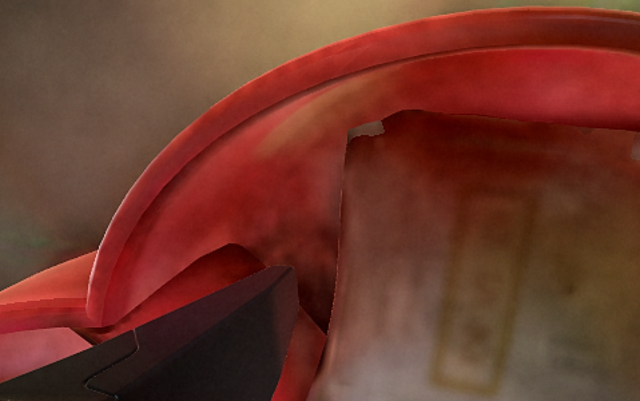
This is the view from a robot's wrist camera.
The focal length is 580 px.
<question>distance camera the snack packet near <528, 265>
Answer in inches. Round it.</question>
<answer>Roughly 4 inches.</answer>
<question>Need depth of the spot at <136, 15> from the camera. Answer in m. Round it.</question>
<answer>The camera is 0.13 meters from the spot at <136, 15>.</answer>
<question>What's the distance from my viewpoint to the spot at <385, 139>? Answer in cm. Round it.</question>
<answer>Depth: 12 centimeters.</answer>
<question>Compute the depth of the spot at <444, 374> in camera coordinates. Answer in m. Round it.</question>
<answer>About 0.11 meters from the camera.</answer>
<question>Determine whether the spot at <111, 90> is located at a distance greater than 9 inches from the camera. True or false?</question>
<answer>false</answer>
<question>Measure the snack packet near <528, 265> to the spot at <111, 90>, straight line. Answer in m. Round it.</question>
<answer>Straight line: 0.10 meters.</answer>
